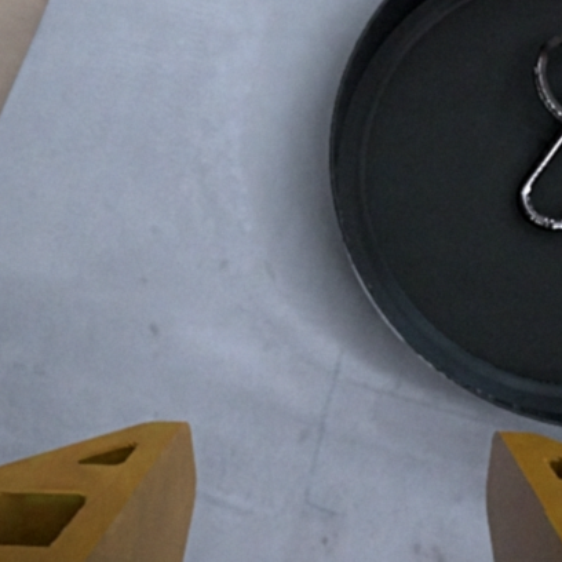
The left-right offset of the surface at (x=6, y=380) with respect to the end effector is 0.109m left.
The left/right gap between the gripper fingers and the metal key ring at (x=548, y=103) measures 0.060m right.
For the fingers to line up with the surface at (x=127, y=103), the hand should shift 0.075m left.
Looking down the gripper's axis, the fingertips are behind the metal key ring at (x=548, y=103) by 0.140m.
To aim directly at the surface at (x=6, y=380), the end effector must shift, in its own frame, down.
